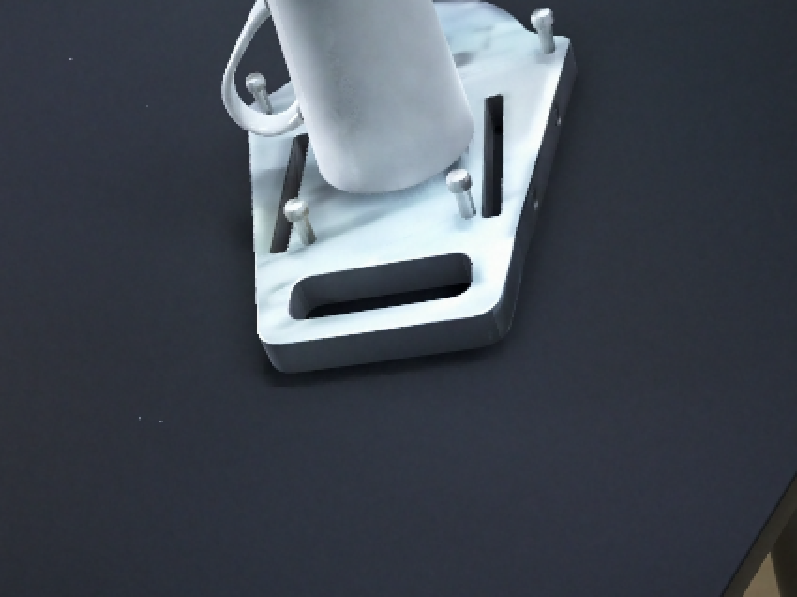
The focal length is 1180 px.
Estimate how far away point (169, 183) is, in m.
0.71
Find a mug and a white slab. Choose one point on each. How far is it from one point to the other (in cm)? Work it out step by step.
Mug: pixel (381, 124), depth ≈ 56.8 cm
White slab: pixel (428, 222), depth ≈ 57.0 cm
Difference in the image plane ≈ 5.2 cm
Depth difference = 57.0 - 56.8 = 0.2 cm
Total distance = √(difference in the image plane² + depth difference²) = √(5.2² + 0.2²) = 5.2 cm
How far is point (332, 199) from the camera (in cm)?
60.8
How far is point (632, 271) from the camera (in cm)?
53.2
